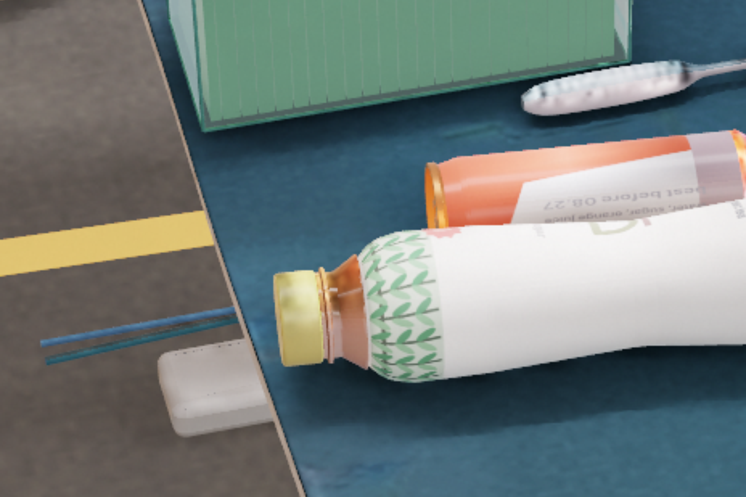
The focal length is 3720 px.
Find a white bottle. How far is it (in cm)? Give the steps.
Pixel: (569, 312)
Endpoints: (565, 223), (579, 356)
Size in pixels = sqrt((579 - 565)**2 + (356 - 223)**2) = 134 px
Physical size ~ 5.5 cm
Depth = focal length * physical size / size in pixels = 3720 * 5.5 / 134 = 152.7 cm
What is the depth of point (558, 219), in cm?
157.8
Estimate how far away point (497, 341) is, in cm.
152.3
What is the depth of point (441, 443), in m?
1.529
